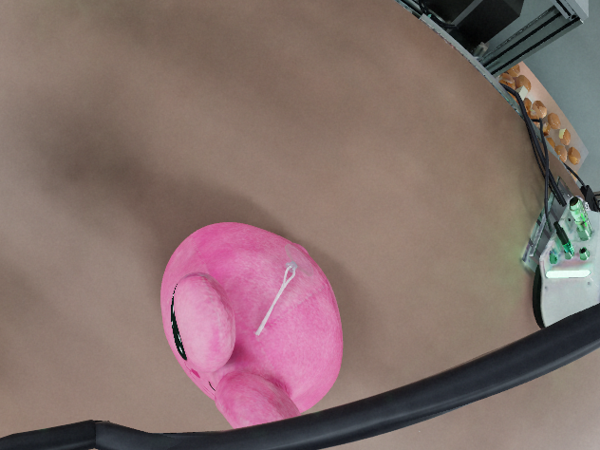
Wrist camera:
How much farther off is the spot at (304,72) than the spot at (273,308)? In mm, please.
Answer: Compared with the spot at (273,308), the spot at (304,72) is farther from the lens by 168 mm.
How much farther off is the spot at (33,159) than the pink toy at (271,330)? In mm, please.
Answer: Compared with the pink toy at (271,330), the spot at (33,159) is farther from the lens by 99 mm.
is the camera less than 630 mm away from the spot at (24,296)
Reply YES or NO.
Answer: YES
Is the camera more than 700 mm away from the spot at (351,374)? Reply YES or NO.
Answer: NO
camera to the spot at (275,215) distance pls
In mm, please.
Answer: Along the camera's viewing axis, the spot at (275,215) is 375 mm out.
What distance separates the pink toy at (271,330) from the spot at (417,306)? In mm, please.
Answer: As the crow flies, the pink toy at (271,330) to the spot at (417,306) is 252 mm.
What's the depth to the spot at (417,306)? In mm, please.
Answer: From the lens, the spot at (417,306) is about 406 mm away.
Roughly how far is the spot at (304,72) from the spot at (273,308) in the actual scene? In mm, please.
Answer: The actual distance between the spot at (304,72) and the spot at (273,308) is close to 296 mm.
